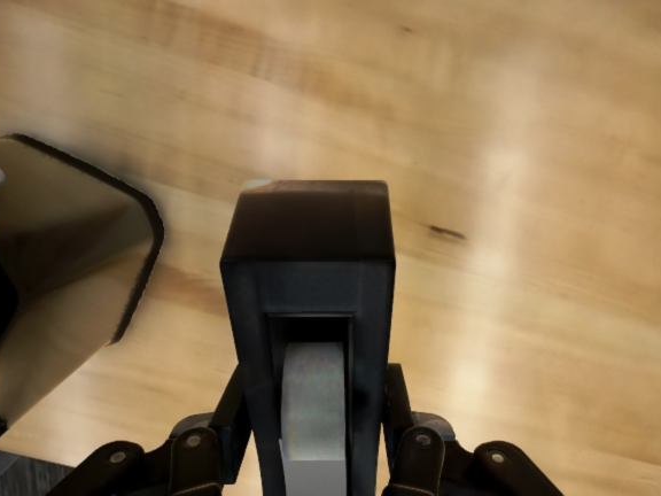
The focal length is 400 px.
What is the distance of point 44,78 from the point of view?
24.6 cm

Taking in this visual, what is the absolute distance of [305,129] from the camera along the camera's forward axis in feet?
0.82

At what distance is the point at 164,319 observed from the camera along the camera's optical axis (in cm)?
28.2

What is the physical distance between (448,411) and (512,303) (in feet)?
0.31

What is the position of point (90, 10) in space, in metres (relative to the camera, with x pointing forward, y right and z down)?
(0.237, -0.140, -0.138)

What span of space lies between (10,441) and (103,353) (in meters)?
0.11

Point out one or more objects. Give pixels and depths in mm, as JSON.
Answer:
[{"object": "black tape dispenser", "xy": [316, 270], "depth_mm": 108}]

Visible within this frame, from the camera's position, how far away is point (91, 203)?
0.698ft

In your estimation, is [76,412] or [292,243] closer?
[292,243]

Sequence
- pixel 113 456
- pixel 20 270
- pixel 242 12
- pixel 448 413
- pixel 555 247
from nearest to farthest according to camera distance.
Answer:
pixel 113 456 → pixel 20 270 → pixel 242 12 → pixel 555 247 → pixel 448 413

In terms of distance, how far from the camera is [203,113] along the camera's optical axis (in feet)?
0.82

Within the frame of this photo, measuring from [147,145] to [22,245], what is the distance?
4.63 inches

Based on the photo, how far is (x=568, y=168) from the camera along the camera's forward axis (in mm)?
254

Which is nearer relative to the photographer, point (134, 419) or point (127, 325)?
point (127, 325)

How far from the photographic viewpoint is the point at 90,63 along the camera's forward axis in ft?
0.80

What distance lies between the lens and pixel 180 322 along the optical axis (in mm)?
282

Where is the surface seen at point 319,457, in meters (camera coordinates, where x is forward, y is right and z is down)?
(0.126, -0.003, 0.066)

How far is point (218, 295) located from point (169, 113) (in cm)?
12.1
